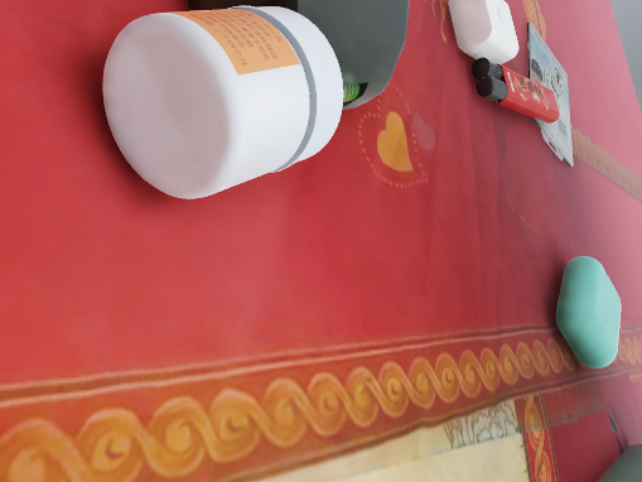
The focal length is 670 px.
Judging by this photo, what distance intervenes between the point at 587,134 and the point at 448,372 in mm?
299

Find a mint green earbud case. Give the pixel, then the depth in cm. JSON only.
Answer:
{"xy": [583, 318], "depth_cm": 31.5}

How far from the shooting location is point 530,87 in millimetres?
368

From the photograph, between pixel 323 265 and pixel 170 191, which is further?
pixel 323 265

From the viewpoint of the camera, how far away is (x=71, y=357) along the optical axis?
0.466ft

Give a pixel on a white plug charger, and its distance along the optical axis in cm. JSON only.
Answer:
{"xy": [495, 23], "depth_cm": 33.1}

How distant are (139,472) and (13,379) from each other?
3.3 centimetres

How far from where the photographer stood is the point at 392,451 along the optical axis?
0.207 m

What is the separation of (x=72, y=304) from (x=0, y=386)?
2.2 centimetres

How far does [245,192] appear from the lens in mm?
194

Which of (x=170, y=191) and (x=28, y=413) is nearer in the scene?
(x=28, y=413)

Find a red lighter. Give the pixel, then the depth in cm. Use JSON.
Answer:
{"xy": [536, 105], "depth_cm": 36.8}

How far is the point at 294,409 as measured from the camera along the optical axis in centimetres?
18.3

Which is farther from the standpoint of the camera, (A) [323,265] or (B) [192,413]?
(A) [323,265]

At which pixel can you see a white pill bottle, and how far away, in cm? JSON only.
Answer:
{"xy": [179, 111], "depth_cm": 15.1}

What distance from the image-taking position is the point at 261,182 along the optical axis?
0.659ft

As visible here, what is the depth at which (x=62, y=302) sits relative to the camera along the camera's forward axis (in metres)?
0.145

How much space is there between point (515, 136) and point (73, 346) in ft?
0.932

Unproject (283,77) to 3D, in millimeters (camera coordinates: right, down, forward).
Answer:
(-8, -37, 154)

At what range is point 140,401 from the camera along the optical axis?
0.493 feet

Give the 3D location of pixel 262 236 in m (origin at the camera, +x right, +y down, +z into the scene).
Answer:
(-0.016, -0.001, 0.194)
